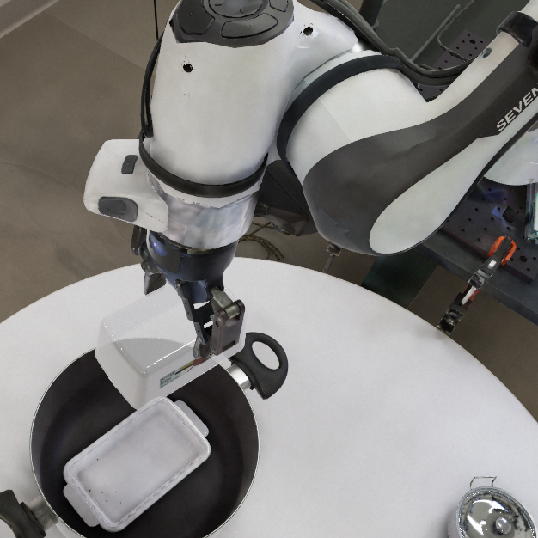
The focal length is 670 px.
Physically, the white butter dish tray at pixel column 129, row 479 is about 7.1 inches in length.
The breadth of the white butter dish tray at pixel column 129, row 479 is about 3.9 inches.
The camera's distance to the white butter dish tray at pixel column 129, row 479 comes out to 31.1 inches.
